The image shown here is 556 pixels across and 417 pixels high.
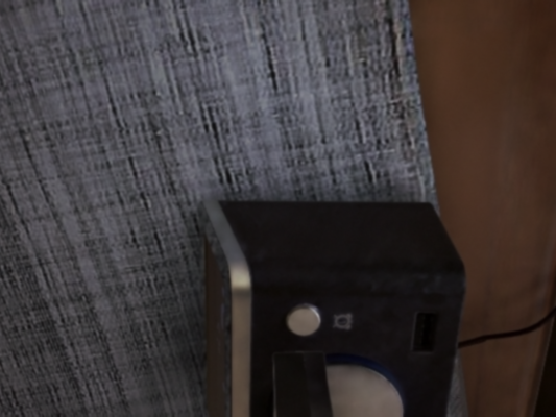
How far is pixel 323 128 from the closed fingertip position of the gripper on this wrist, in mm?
103

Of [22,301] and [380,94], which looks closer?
[380,94]

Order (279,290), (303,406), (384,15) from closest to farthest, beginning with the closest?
(303,406), (279,290), (384,15)

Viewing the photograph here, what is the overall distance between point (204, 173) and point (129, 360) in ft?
0.300

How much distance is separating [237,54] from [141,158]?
5.3 cm

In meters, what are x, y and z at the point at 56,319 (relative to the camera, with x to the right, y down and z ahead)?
(-0.091, 0.046, 0.271)

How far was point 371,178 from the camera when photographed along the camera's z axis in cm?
24.6

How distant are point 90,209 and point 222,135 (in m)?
0.059

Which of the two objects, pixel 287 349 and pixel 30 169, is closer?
pixel 287 349

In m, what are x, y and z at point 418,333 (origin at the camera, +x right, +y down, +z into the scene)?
(0.042, 0.037, 0.200)

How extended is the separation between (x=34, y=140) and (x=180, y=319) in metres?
0.091

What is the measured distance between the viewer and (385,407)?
205 mm

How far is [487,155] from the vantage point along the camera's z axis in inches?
9.74

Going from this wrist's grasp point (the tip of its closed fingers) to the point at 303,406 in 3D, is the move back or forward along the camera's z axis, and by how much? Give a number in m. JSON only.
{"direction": "back", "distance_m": 0.024}

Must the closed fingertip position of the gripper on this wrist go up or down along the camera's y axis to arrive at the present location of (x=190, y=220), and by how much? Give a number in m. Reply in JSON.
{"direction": "up", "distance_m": 0.040}

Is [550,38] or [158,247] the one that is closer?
[550,38]

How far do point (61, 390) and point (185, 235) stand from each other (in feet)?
0.309

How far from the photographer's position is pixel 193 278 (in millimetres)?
263

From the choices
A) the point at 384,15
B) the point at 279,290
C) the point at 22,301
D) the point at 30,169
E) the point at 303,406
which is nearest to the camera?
the point at 303,406

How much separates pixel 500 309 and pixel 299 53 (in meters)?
0.134

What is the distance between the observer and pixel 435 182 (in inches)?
9.88

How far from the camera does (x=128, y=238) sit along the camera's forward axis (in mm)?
256

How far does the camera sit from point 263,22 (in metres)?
0.225

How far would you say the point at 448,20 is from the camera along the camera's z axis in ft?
0.748

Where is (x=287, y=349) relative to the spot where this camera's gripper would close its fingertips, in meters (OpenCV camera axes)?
(-0.002, -0.002, 0.032)

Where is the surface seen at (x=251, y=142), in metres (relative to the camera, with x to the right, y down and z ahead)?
(-0.010, -0.024, 0.241)

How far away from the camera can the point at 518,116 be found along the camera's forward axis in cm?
24.2
